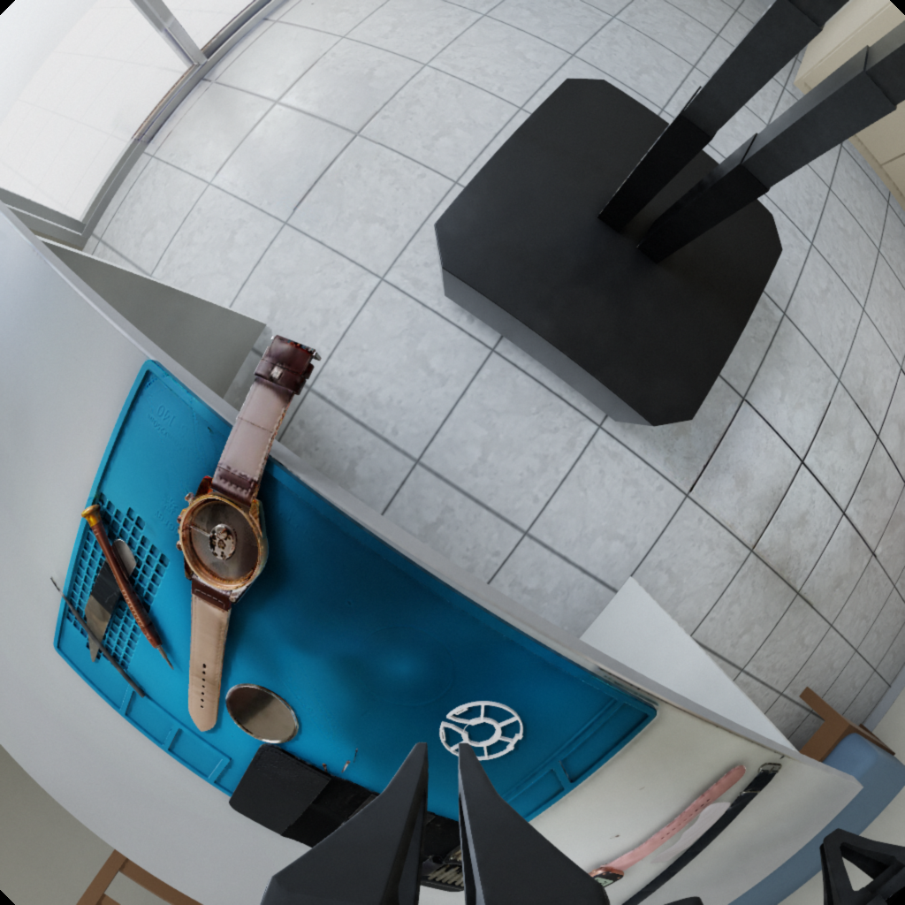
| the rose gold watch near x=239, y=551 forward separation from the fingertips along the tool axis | 8.6 centimeters. |
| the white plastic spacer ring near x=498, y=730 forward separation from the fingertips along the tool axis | 8.7 centimeters. |
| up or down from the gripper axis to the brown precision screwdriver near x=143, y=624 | Down. |
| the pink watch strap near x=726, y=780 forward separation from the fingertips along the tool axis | 8.5 centimeters. |
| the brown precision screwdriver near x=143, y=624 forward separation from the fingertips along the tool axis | 8.2 centimeters. |
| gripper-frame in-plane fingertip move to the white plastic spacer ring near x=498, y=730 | Right 2.9 centimeters; down 7.1 centimeters. |
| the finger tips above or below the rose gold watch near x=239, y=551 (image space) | Below. |
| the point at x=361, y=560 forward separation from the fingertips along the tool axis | 9.0 centimeters. |
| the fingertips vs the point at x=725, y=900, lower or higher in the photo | Higher. |
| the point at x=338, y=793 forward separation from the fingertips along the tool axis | 8.7 centimeters. |
